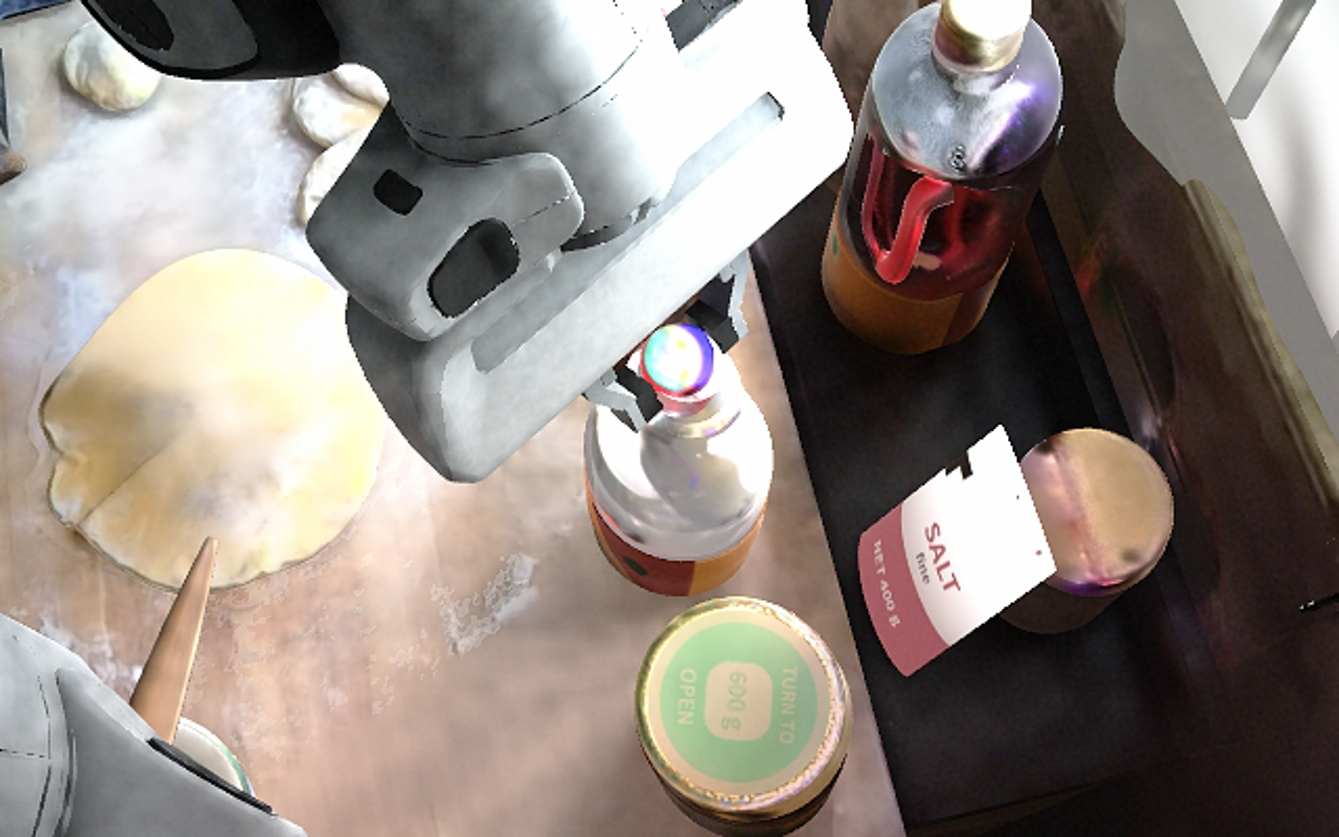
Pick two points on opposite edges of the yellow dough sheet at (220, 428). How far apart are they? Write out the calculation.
True size ≈ 18.9 cm
Edge pixels: (107, 560), (337, 292)
Apparent size = √((337 − 107)² + (560 − 292)²) = 353 px
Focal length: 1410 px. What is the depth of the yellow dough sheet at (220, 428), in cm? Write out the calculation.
Depth = focal length × true size / apparent size = 1410 × 18.9 / 353 = 75.5 cm
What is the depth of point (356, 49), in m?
0.410
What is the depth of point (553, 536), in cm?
74.6
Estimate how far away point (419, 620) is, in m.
0.733
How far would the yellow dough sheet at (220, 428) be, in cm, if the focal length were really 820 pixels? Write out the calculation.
Depth = focal length × true size / apparent size = 820 × 18.9 / 353 = 43.9 cm
